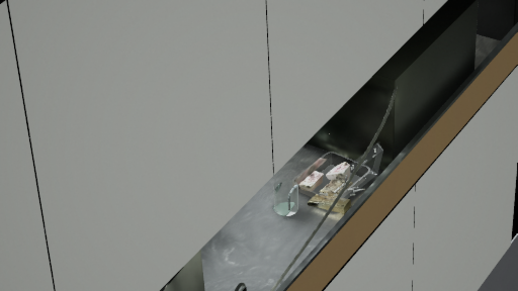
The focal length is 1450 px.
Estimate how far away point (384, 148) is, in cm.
425.4
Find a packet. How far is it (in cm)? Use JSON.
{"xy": [317, 176], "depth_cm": 427.8}
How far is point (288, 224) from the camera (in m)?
4.142
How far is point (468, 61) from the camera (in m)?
4.548
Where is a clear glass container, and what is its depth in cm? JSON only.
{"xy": [286, 199], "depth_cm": 413.4}
